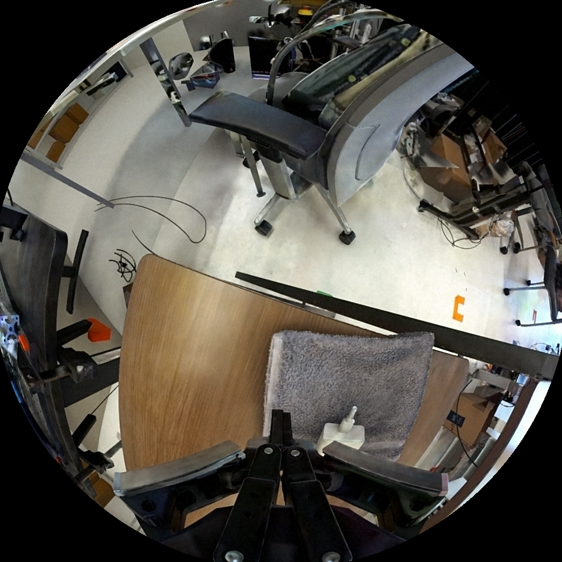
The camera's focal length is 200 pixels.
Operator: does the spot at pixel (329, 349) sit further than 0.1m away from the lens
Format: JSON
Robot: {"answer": true}
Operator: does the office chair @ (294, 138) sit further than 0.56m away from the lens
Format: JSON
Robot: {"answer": false}
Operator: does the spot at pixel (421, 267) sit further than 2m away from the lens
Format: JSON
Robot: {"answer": false}
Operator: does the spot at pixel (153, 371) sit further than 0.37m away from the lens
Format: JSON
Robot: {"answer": false}
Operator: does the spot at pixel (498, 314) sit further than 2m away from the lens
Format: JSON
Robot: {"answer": false}
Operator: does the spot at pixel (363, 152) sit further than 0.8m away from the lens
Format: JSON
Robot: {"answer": false}
